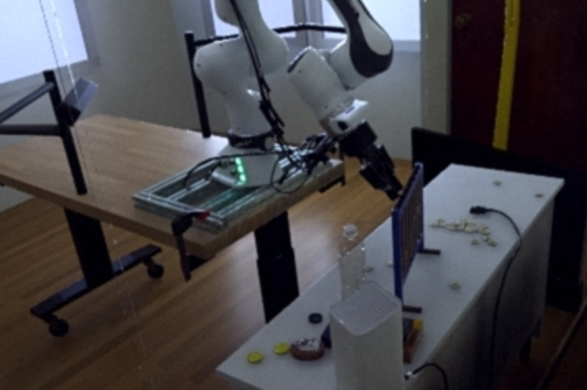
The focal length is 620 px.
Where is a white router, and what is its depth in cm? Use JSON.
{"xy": [358, 359], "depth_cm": 103.5}
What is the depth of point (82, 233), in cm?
256.9
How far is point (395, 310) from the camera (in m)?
1.033
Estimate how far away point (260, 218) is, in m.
1.676
